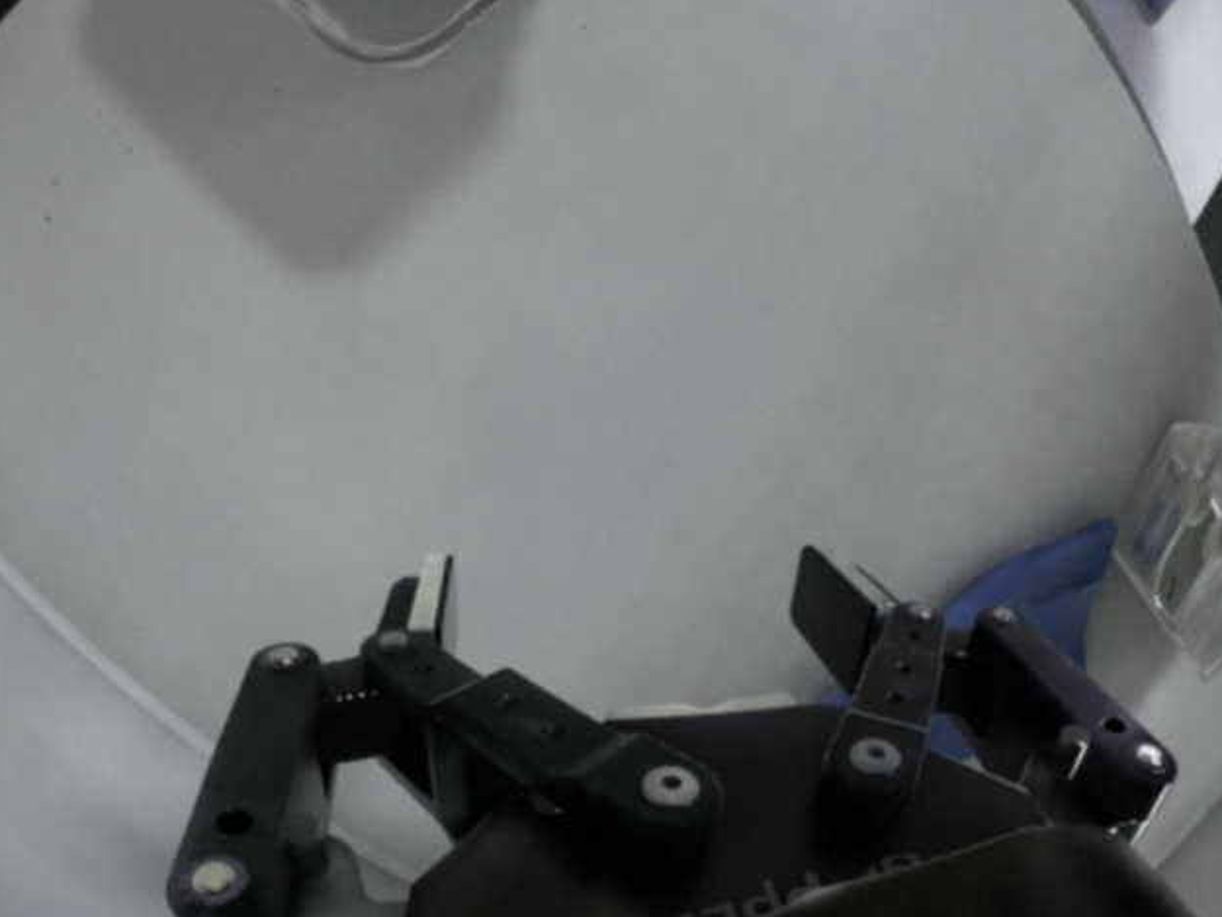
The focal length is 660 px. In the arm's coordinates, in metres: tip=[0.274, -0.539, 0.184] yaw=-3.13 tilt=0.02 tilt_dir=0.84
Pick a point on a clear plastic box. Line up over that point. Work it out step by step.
Clear plastic box: pixel (1181, 478)
Going straight down, the gripper lands at: (586, 465)
Offset right in the image ≈ 0.323 m
Offset up in the image ≈ -0.006 m
Image right, in the arm's axes = (cos(yaw), sin(yaw)) = (cos(-3.13), sin(-3.13)) = (-1.000, -0.012)
Image up, in the arm's axes = (-sin(yaw), cos(yaw)) = (0.012, -1.000)
Move = offset right × image right + offset up × image up = 0.323 × (-1.000, -0.012) + (-0.006) × (0.012, -1.000) = (-0.323, 0.002) m
New position = tip + move = (0.274, -0.539) + (-0.323, 0.002) = (-0.049, -0.537) m
Length of the move = √((-0.323)² + 0.002²) = 0.323 m
Lined up before moving (within 0.02 m)? 0.323 ≥ 0.02, so no
